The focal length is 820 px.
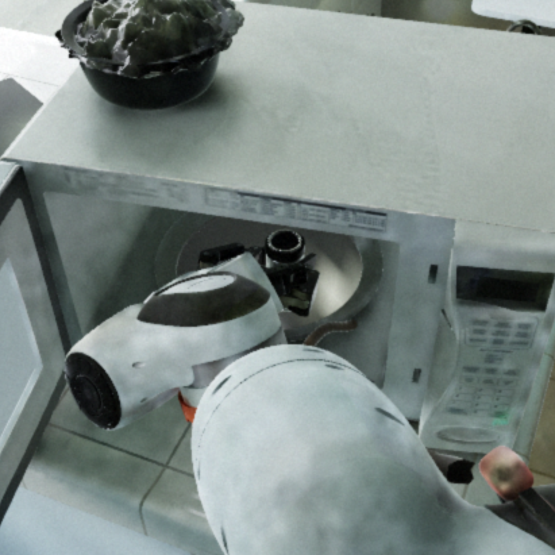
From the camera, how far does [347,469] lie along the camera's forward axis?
321mm

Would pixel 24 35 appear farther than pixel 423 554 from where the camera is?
Yes

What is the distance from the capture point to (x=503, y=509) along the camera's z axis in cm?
32.9

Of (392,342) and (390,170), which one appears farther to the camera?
(392,342)

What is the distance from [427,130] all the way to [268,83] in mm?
179

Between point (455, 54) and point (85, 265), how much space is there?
0.472 metres

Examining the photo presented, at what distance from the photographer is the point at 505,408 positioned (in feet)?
2.684

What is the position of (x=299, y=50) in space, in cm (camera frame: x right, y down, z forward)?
(2.4, -25.0, 91.3)

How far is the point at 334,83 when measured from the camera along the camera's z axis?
0.864 meters

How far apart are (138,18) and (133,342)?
1.067 feet

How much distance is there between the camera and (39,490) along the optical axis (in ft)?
3.023

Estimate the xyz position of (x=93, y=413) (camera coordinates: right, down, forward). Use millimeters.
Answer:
(-148, 110, 664)

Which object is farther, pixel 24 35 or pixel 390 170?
pixel 24 35

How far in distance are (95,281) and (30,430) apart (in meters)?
0.188

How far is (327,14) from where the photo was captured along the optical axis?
975mm

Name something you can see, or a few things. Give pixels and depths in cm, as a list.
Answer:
- black bowl (164,37): 78.1 cm

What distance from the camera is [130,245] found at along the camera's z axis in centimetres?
105.1

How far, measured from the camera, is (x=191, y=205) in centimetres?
76.8
